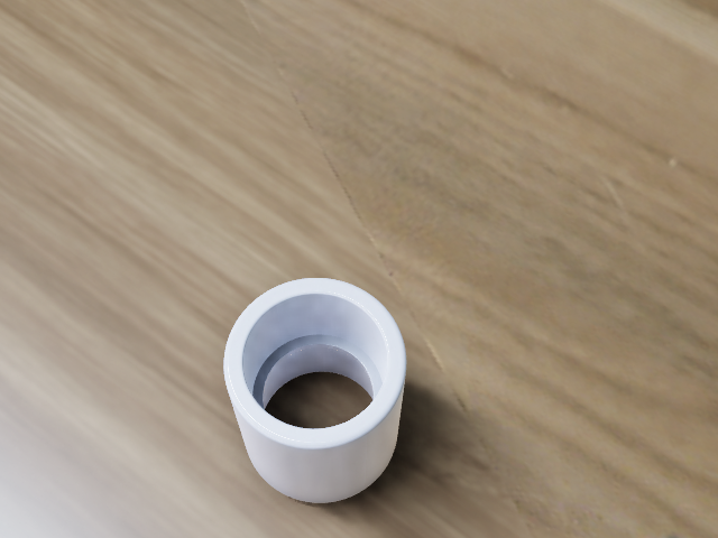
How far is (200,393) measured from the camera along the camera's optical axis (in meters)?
0.23

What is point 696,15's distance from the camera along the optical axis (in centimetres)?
27.7

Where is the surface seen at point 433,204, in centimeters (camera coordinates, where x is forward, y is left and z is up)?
(25.1, -1.8, 1.6)

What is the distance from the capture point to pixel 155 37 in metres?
0.27

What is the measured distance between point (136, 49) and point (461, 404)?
12.6 centimetres

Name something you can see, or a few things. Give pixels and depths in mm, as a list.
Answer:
- white connector [327, 324]: 207 mm

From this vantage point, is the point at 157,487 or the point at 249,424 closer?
the point at 249,424

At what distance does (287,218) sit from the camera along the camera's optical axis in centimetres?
24.9

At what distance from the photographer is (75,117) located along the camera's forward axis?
261mm

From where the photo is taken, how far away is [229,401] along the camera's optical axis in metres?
0.23

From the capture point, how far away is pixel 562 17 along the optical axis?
27.6 cm

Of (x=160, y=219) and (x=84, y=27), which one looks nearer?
(x=160, y=219)

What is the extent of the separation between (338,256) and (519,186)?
0.158 feet

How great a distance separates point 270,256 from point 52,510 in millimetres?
74

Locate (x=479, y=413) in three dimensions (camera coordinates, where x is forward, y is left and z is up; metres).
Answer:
(0.228, -0.026, -0.032)

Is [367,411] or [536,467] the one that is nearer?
[367,411]

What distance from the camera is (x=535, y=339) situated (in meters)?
0.24

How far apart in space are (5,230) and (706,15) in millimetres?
189
